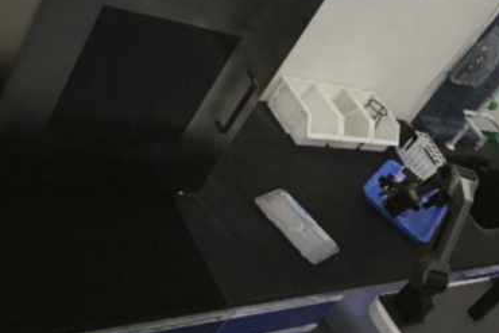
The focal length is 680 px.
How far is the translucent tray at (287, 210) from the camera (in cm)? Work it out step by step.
Actual span: about 24.5 cm
Edge pixels: (268, 194), (326, 257)
Span in the image = sqrt((326 - 268)^2 + (257 - 194)^2) = 86 px
Depth = focal length * actual span / span in the image = 680 * 24.5 / 86 = 193.7 cm
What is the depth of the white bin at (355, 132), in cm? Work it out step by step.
Actual span: about 24.0 cm
Edge pixels: (340, 86), (353, 148)
Span in the image = sqrt((353 - 340)^2 + (148 - 86)^2) = 63 px
Depth = focal length * actual span / span in the image = 680 * 24.0 / 63 = 259.0 cm
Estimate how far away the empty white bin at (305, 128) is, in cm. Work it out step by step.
Actual span: about 25.4 cm
Edge pixels: (281, 82), (327, 143)
Span in the image = sqrt((327 - 281)^2 + (143 - 82)^2) = 76 px
Depth = focal length * actual span / span in the image = 680 * 25.4 / 76 = 227.3 cm
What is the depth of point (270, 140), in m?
2.165
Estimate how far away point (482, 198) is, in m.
3.188
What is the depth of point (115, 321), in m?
1.338
